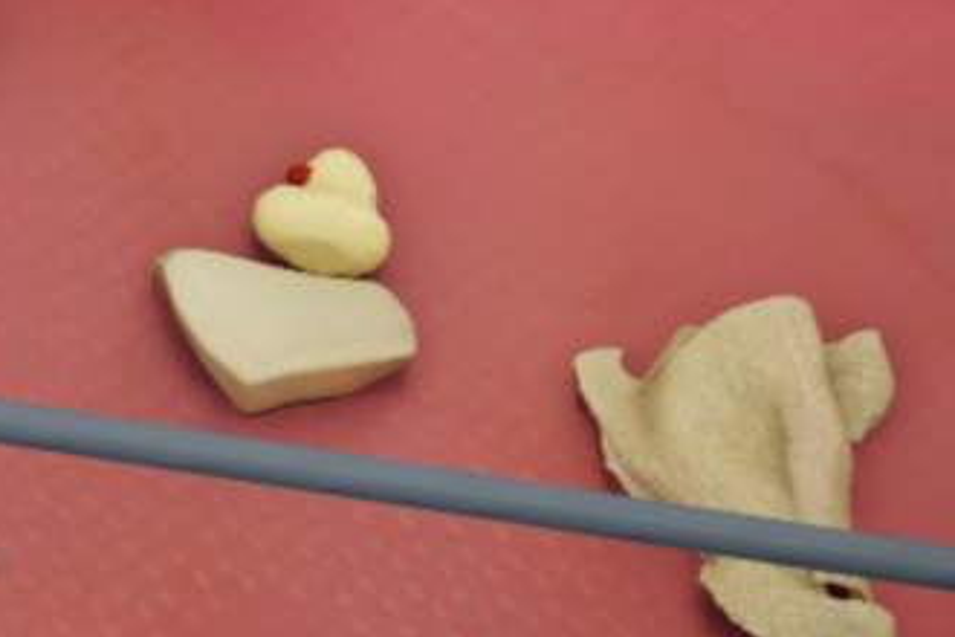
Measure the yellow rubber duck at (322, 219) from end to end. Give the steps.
Physical size ≈ 2.9 cm
Opposite edges: (262, 240), (375, 202)
Apparent size = √((375 - 262)² + (240 - 202)²) = 119 px
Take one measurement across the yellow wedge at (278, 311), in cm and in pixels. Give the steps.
Physical size ≈ 4.1 cm
Opposite edges: (196, 353), (347, 278)
Apparent size = √((347 - 196)² + (353 - 278)²) = 169 px
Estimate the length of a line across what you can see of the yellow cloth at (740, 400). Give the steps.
Physical size ≈ 7.4 cm
Opposite edges: (576, 375), (879, 422)
Apparent size = √((879 - 576)² + (422 - 375)²) = 307 px
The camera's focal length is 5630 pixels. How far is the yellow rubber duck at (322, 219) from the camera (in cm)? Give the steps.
Depth = focal length · physical size / apparent size = 5630 · 2.9 / 119 = 137.2 cm
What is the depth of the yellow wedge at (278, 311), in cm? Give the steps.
Depth = focal length · physical size / apparent size = 5630 · 4.1 / 169 = 136.6 cm
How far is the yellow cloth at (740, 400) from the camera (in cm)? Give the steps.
Depth = focal length · physical size / apparent size = 5630 · 7.4 / 307 = 135.7 cm
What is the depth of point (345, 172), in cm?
139.0
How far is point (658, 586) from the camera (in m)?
1.353
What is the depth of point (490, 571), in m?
1.354
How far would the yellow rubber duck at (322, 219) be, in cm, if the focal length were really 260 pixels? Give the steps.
Depth = focal length · physical size / apparent size = 260 · 2.9 / 119 = 6.3 cm
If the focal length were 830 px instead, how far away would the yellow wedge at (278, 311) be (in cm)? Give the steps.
Depth = focal length · physical size / apparent size = 830 · 4.1 / 169 = 20.1 cm
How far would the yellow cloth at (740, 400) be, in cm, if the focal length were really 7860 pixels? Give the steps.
Depth = focal length · physical size / apparent size = 7860 · 7.4 / 307 = 189.5 cm
